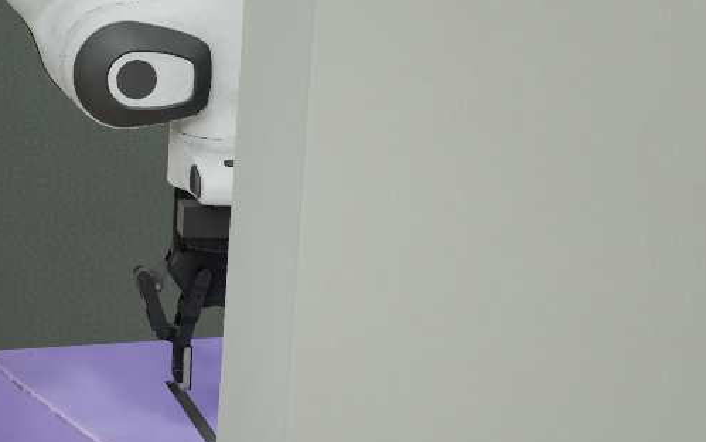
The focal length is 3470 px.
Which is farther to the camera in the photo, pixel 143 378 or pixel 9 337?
pixel 9 337

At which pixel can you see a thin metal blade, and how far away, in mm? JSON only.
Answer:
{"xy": [197, 415], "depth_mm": 2914}

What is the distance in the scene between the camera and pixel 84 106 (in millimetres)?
2750

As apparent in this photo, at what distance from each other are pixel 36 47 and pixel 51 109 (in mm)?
1738

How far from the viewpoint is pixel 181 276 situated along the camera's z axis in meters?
2.83

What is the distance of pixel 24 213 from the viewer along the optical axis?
15.139 feet

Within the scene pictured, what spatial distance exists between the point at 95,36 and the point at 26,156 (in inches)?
73.83

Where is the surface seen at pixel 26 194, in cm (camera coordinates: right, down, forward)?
(-43.5, -3.5, 460.9)

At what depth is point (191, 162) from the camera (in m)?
2.78

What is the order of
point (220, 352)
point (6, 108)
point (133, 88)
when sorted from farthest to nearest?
point (6, 108)
point (220, 352)
point (133, 88)

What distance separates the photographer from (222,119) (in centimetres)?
277.9

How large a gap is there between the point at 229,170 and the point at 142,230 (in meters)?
1.91

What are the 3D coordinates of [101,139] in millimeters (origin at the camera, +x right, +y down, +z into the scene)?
(-335, -108, 4614)

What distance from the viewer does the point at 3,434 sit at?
9.928ft

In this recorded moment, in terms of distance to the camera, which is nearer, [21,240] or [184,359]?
[184,359]

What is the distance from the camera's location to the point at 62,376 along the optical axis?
301.8 centimetres

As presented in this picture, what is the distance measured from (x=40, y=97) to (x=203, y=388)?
5.357ft

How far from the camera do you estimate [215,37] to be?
9.052ft
